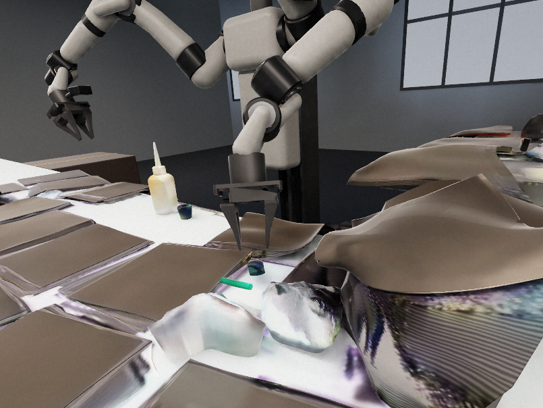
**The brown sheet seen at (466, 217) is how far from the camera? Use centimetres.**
Looking through the camera, the brown sheet seen at (466, 217) is about 32.8 cm away.

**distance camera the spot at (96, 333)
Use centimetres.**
The spot at (96, 333) lies at roughly 40.2 cm from the camera.

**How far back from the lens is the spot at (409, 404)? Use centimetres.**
Seen from the camera, the spot at (409, 404) lies at a depth of 26.2 cm.

